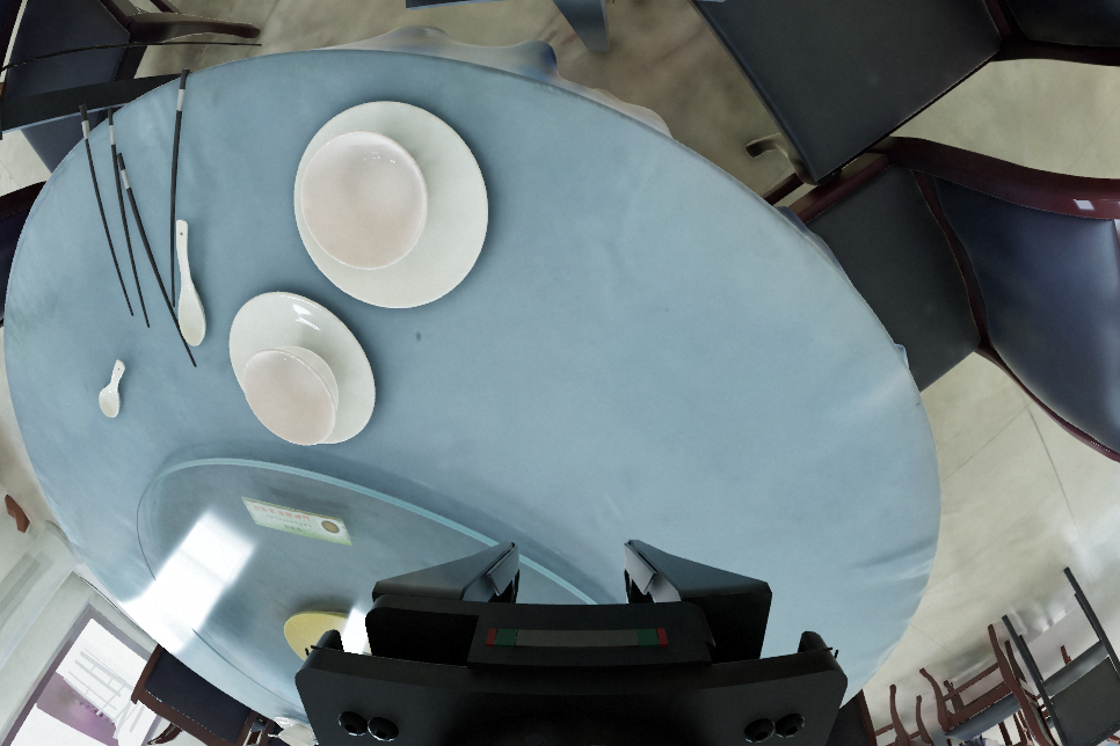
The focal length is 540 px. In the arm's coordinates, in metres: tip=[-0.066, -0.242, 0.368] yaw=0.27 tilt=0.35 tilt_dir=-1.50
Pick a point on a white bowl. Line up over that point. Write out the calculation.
White bowl: at (350, 221)
Where the gripper would land: (600, 268)
Error right in the image ≈ -0.212 m
Error up in the image ≈ 0.049 m
Image right, in the arm's axes = (cos(yaw), sin(yaw)) = (cos(0.27), sin(0.27)) = (0.964, 0.267)
Image up, in the arm's axes = (-sin(yaw), cos(yaw)) = (-0.267, 0.964)
Move = error right × image right + error up × image up = -0.212 × (0.964, 0.267) + 0.049 × (-0.267, 0.964) = (-0.217, -0.009) m
Target = tip + move = (-0.066, -0.242) + (-0.217, -0.009) = (-0.283, -0.251) m
Distance to move = √((-0.217)² + (-0.009)²) = 0.217 m
Already lined up (within 0.02 m)? 0.217 ≥ 0.02, so no
